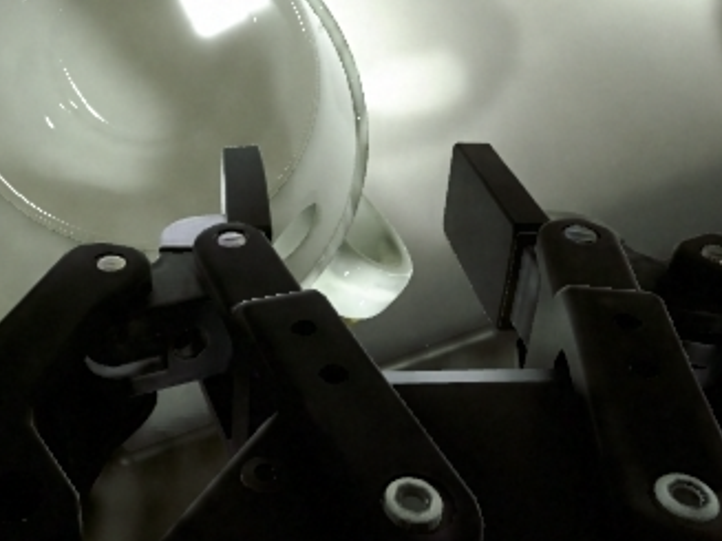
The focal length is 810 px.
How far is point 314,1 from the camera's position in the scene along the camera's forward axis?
0.497 ft

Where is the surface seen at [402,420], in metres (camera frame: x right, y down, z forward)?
(0.004, 0.015, 0.086)

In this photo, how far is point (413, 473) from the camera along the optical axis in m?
0.080

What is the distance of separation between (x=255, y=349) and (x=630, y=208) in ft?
0.667

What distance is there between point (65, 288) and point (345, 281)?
0.094 metres

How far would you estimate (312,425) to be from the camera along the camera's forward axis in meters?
0.084

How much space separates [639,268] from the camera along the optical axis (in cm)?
13.6

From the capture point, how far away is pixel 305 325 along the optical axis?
99mm

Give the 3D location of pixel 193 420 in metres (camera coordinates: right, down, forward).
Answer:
(-0.064, 0.056, 0.305)

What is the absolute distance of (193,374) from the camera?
0.125m

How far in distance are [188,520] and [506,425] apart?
0.124 feet

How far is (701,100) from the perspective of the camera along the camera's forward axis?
10.13 inches

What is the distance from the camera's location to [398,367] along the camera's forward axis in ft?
0.980

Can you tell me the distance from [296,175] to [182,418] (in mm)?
131

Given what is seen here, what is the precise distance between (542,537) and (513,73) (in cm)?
18.6

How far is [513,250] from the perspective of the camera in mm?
141

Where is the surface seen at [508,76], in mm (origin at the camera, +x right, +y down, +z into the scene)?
(43, -59, 248)
